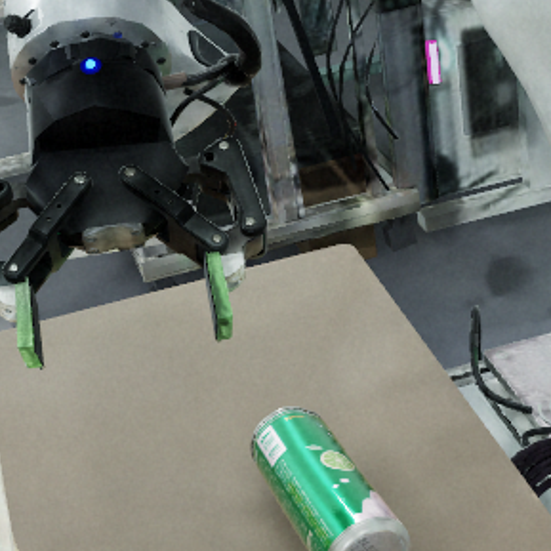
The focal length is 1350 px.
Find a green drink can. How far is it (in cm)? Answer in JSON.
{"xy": [346, 511], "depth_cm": 75.6}
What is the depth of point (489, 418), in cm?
109.3
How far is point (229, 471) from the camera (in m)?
0.894
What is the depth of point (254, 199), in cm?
66.8
